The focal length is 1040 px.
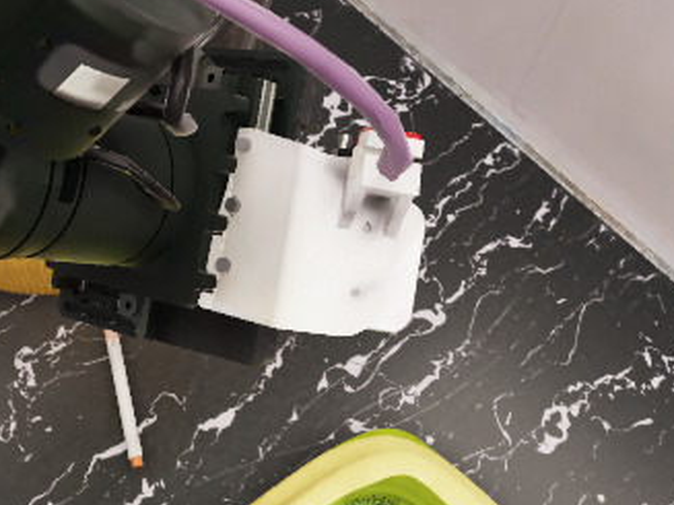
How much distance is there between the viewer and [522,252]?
0.849 m

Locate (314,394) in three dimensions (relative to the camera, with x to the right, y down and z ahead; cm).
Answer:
(-1.7, 10.6, 77.5)

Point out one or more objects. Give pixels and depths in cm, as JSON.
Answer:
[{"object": "white pen", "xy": [132, 444], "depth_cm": 73.4}]

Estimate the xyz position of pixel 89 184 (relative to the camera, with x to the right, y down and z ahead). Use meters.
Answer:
(-0.074, -0.020, 0.320)

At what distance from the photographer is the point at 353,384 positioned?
30.78 inches

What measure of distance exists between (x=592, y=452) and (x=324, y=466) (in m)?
0.236

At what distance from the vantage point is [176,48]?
266 mm

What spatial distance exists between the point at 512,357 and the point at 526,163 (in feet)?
0.592

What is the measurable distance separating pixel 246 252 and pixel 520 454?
1.609 feet

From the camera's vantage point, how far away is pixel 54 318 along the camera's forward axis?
0.778 meters

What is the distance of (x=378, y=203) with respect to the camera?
0.319 metres

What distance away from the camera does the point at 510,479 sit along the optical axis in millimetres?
763

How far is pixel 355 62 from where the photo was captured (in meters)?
0.912

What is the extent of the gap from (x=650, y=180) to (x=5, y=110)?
0.673 metres

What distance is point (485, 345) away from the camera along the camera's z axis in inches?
31.83
